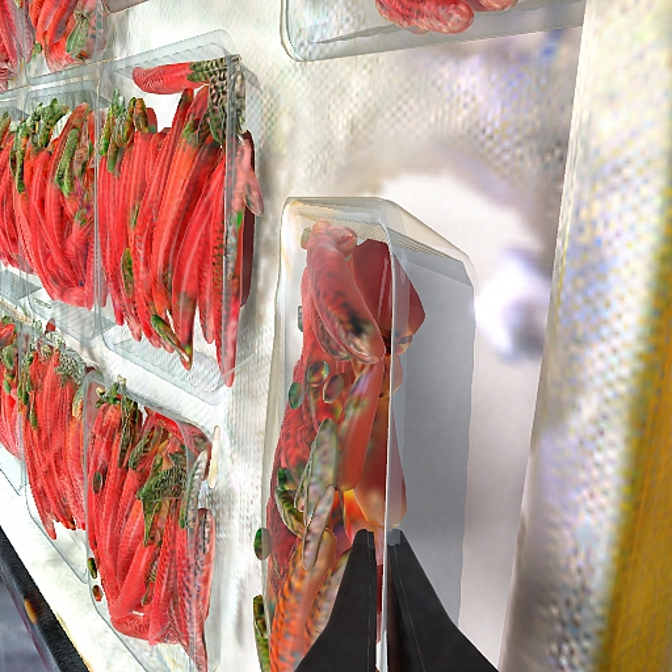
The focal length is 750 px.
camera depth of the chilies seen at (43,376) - 0.428 m
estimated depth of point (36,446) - 0.434 m
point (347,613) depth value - 0.107 m
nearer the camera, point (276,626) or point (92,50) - point (276,626)
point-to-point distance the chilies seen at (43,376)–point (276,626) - 0.330 m
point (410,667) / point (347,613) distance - 0.012 m
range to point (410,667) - 0.101 m
